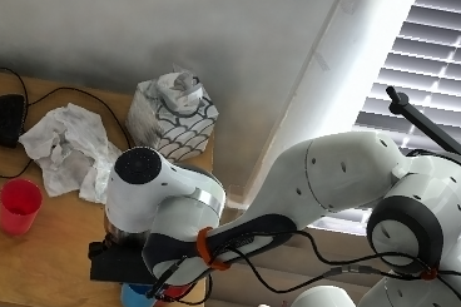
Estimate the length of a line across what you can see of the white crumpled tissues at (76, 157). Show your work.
Real span ≈ 19.7 cm
Endpoints: (50, 111), (101, 202)
Span in pixels = √((101 − 50)² + (202 − 111)²) = 104 px
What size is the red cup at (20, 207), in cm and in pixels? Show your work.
Real span ≈ 9.7 cm
Endpoints: (20, 179), (20, 234)
Span in pixels = 234 − 179 = 55 px
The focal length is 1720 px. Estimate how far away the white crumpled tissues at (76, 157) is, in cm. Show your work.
Depth = focal length × real span / span in pixels = 1720 × 19.7 / 104 = 325.8 cm
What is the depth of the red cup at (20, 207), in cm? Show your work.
Depth = focal length × real span / span in pixels = 1720 × 9.7 / 55 = 303.3 cm
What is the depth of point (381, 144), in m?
2.37
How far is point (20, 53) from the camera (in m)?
3.26
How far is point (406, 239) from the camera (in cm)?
228.8
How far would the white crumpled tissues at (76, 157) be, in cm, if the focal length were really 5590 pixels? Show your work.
Depth = focal length × real span / span in pixels = 5590 × 19.7 / 104 = 1058.9 cm
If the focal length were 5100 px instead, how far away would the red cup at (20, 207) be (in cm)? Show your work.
Depth = focal length × real span / span in pixels = 5100 × 9.7 / 55 = 899.5 cm
